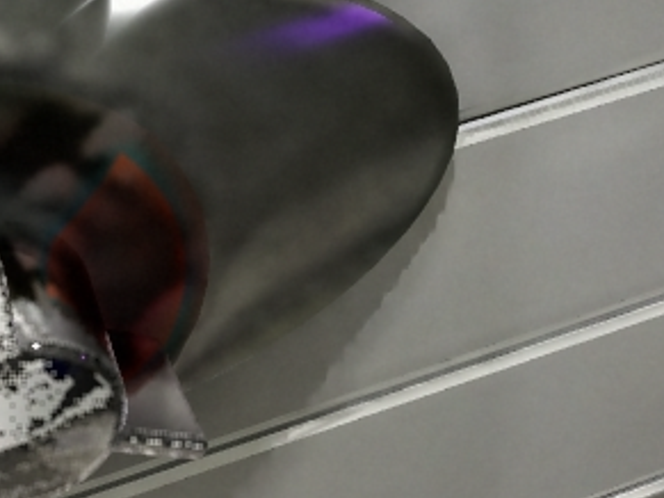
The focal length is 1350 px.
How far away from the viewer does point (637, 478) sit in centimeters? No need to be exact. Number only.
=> 41
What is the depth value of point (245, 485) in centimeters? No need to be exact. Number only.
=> 34
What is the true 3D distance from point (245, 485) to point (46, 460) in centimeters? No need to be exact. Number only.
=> 12
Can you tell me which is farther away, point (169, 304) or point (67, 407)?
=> point (169, 304)
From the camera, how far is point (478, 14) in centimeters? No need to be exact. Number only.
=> 29
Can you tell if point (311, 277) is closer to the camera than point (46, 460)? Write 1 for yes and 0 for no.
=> 0
